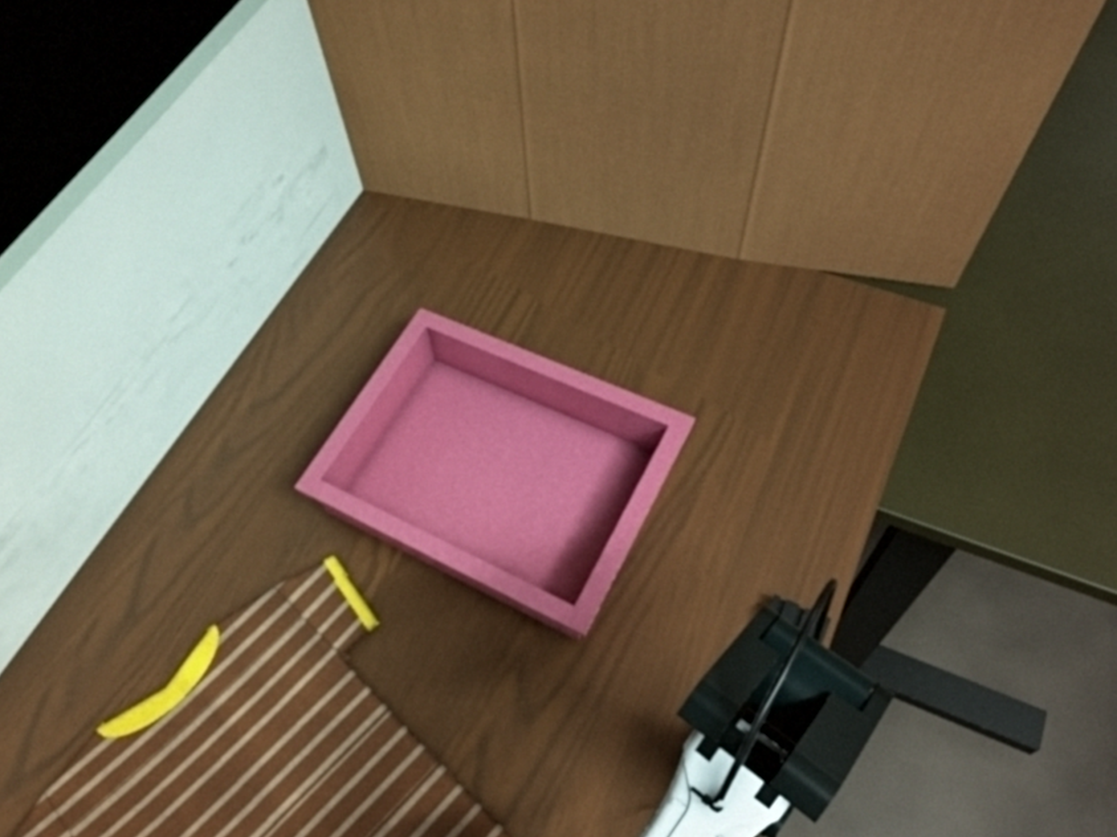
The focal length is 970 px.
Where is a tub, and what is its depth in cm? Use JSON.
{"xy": [449, 429], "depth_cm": 122.0}
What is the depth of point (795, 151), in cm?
112.5
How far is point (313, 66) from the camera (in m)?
1.244
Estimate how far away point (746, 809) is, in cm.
55.2
